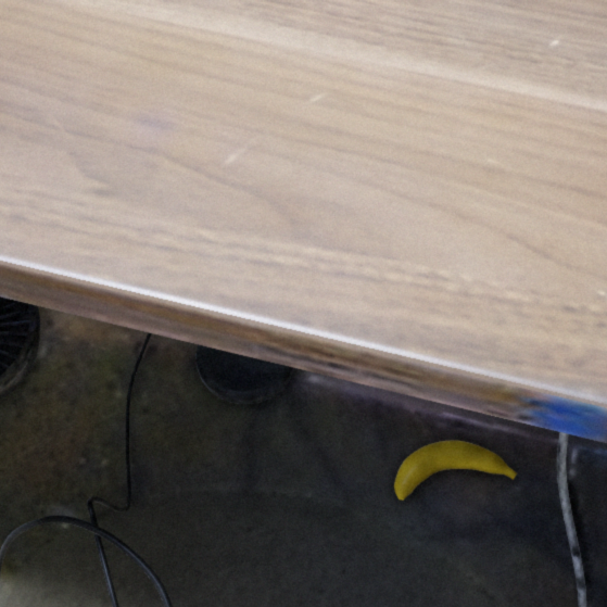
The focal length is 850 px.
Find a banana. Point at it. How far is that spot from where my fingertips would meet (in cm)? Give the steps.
Where the fingertips would meet: pixel (324, 595), depth ≈ 11.1 cm
Banana: pixel (464, 456), depth ≈ 110.8 cm
Ahead = object depth - fingertip depth = 110.8 - 11.1 = 99.7 cm
Right of the fingertips ≈ 14.7 cm
Down from the fingertips ≈ 15.1 cm
Distance = √(ahead² + right² + down²) = √(99.7² + 14.7² + 15.1²) = 101.9 cm
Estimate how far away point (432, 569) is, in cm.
106.8
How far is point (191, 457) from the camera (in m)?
1.132
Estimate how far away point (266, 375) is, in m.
1.162
